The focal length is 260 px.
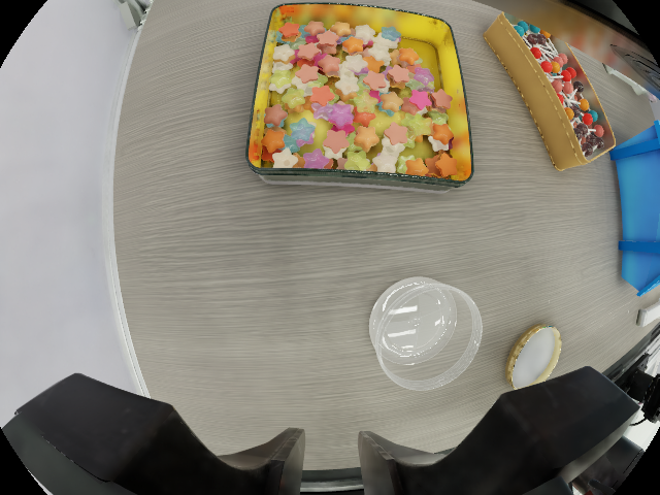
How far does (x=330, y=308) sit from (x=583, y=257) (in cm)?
32.3

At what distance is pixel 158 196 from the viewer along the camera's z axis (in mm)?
209

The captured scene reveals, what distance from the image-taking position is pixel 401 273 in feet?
0.702

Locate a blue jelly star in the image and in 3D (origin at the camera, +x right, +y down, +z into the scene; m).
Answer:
[300, 132], at (-0.023, -0.089, 0.187)

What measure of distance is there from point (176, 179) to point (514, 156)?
0.336 meters

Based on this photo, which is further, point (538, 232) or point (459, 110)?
point (538, 232)

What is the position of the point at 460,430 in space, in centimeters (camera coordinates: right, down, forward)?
(15.4, 21.5, 22.4)

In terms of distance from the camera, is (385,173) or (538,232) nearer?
(385,173)

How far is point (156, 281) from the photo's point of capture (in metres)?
0.213

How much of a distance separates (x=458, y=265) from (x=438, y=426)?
0.184 metres

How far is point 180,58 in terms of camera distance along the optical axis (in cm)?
20.1

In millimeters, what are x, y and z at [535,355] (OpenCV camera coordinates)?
(242, 127, 218)

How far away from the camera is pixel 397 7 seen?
20.0 cm

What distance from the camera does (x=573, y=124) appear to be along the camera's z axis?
19.3 cm

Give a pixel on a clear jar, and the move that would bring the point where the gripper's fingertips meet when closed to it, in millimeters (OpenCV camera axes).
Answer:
[438,323], offset (98, -19, 109)

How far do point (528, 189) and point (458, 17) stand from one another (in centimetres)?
22.9

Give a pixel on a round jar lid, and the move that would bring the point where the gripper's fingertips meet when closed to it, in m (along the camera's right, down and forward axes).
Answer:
(538, 356), offset (0.248, 0.043, 0.115)

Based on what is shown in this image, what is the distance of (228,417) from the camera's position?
0.220m

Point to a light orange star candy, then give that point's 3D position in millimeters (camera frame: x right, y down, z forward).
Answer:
[367, 140], at (29, -83, 189)

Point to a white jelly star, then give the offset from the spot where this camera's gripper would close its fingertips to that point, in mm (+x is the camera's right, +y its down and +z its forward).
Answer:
(284, 156), offset (-36, -157, 85)

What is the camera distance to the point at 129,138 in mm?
205

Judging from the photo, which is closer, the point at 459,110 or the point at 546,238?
the point at 459,110
